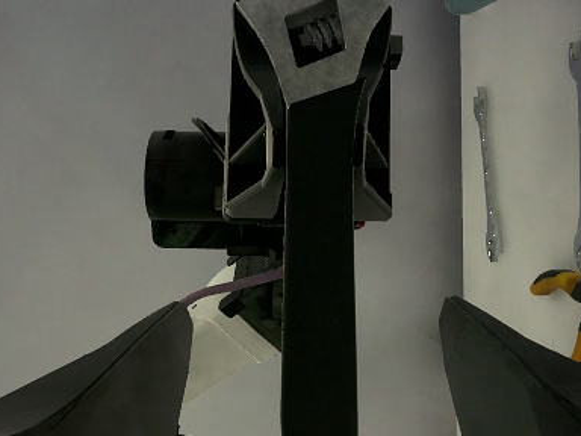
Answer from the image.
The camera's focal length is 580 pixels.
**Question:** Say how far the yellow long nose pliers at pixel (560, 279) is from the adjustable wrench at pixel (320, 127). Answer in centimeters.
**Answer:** 31.4 centimeters

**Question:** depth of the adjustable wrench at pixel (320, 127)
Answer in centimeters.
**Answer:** 17.5 centimeters

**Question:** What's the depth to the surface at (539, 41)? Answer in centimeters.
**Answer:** 46.8 centimeters

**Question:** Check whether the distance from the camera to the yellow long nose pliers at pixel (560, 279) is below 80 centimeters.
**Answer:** yes

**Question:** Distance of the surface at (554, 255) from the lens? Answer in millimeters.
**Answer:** 464 millimeters

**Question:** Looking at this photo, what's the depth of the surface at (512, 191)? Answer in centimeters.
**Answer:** 55.2 centimeters

